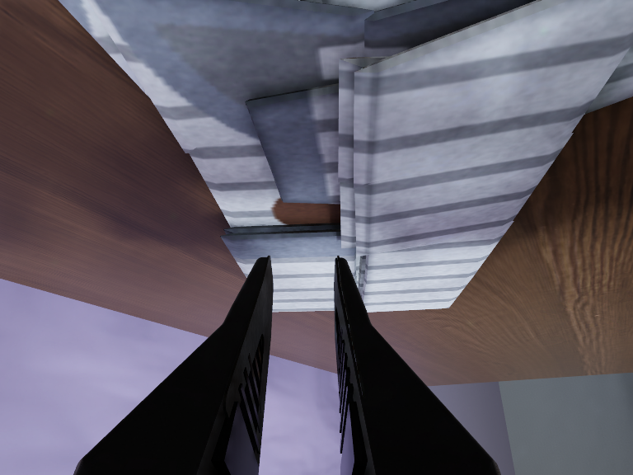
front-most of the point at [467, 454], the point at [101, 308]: The point at [467, 454]
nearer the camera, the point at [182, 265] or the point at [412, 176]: The point at [412, 176]
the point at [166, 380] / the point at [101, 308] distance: 37.5 cm
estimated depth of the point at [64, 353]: 36.7 cm
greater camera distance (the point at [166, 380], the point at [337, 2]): The point at [337, 2]
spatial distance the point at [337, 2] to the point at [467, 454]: 11.8 cm
